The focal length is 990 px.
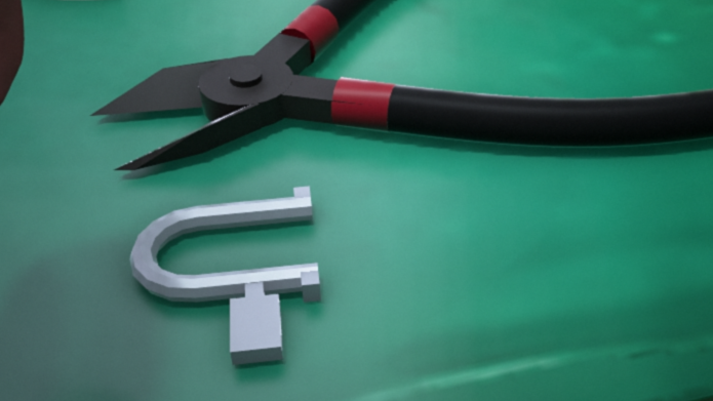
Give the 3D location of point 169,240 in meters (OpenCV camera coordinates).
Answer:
(-0.034, 0.007, 0.182)

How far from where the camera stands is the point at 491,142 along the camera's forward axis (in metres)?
0.200

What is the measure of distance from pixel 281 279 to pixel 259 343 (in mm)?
15

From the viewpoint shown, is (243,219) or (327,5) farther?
(327,5)

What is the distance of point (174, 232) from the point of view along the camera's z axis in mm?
181

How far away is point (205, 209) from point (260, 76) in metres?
0.039

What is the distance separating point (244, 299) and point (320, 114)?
5.5 cm

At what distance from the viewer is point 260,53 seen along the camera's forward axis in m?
0.219

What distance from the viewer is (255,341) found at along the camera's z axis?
0.157m

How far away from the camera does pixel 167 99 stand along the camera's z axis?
0.214 m

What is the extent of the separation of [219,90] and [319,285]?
60 mm

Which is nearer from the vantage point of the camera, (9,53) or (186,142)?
(9,53)

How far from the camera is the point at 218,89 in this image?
0.682 ft

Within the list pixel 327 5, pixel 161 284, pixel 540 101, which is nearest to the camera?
pixel 161 284

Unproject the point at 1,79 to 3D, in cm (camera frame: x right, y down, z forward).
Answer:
(-4.5, -1.5, 12.8)

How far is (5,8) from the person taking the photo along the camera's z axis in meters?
0.133

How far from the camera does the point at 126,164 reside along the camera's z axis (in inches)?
7.76
